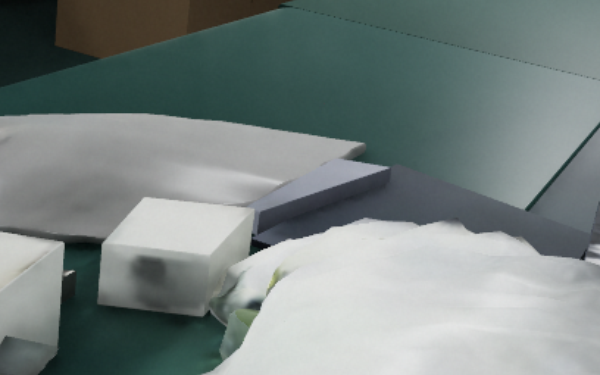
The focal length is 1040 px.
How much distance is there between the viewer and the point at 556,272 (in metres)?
0.39

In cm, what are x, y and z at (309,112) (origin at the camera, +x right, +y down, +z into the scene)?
(0.7, -5.6, 77.5)

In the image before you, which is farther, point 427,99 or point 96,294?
point 427,99

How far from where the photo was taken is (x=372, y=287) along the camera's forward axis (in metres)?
0.34

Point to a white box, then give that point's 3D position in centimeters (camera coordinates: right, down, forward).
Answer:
[141,268], at (-7.0, 3.6, 45.7)

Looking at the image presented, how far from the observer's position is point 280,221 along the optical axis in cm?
56.8

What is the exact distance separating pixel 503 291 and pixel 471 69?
2.055ft

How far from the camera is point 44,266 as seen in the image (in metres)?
0.39

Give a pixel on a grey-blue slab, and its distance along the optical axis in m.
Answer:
[316, 184], 0.599 m

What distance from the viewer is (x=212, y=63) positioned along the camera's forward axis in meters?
0.86

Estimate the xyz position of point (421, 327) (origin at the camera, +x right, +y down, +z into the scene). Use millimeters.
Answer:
(37, 42, 316)

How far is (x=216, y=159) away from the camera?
0.59 m

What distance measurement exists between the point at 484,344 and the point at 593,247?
191 mm

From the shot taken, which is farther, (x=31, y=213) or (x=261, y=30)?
(x=261, y=30)

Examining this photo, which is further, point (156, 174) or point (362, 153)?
point (362, 153)

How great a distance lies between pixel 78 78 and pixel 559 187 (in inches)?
14.11

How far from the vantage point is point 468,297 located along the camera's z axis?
0.35m

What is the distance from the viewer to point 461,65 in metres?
0.98

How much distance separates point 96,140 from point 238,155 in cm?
8.7
